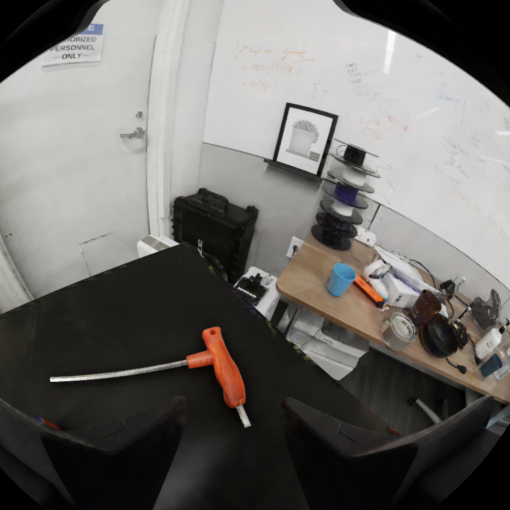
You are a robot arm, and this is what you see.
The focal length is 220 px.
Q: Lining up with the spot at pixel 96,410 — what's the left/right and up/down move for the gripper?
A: left by 11.4 centimetres / down by 5.3 centimetres
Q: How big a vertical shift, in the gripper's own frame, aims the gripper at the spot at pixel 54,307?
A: up by 2.2 centimetres
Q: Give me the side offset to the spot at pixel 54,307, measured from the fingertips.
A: left by 20.9 centimetres
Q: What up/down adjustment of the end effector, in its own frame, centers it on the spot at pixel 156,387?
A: down by 3.3 centimetres
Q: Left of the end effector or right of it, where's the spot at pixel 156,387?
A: left
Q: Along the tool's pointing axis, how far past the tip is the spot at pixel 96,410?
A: 4.9 centimetres
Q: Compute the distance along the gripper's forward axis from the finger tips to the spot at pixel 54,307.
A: 10.3 centimetres
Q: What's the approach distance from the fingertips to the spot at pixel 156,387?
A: 7.8 centimetres
